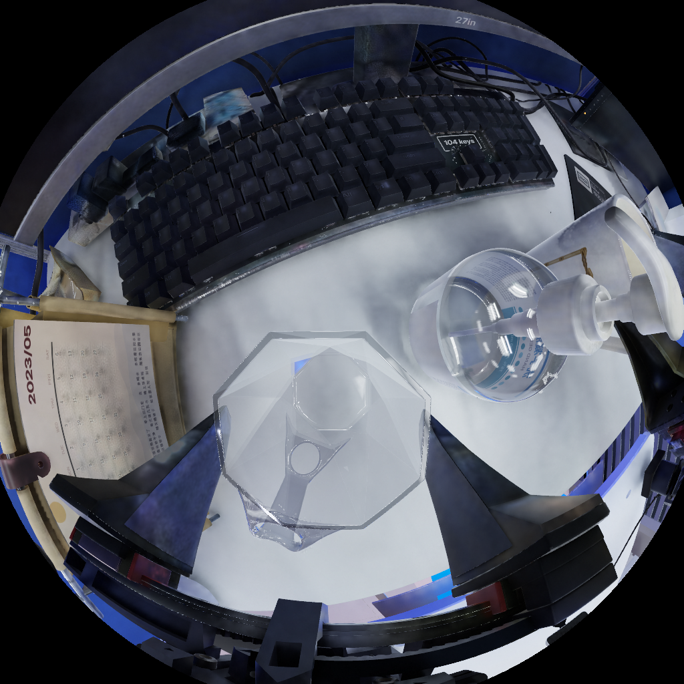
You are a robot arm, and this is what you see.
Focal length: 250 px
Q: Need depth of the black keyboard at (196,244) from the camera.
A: Roughly 150 millimeters.
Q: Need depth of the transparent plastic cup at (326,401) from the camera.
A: Roughly 179 millimeters.
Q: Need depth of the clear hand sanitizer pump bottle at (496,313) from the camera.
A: Roughly 91 millimeters.
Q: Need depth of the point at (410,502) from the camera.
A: Roughly 183 millimeters.
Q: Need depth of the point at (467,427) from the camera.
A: Roughly 184 millimeters.
